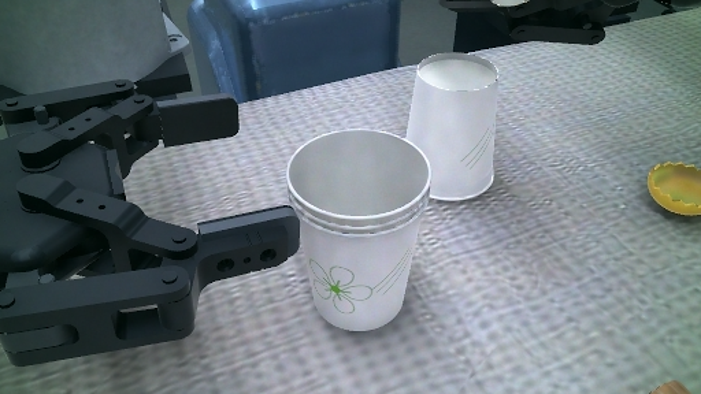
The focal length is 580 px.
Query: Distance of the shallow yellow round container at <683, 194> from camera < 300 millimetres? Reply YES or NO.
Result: NO
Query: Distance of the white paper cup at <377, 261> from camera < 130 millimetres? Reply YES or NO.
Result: NO
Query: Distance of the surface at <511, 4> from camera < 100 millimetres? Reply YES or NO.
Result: NO
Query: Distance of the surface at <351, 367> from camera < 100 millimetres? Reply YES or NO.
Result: NO
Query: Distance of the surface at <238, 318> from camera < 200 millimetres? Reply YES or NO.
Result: NO
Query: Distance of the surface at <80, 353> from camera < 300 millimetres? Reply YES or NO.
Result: YES
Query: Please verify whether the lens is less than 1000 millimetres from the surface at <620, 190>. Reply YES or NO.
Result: YES
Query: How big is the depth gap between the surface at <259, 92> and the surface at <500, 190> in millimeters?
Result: about 264 millimetres
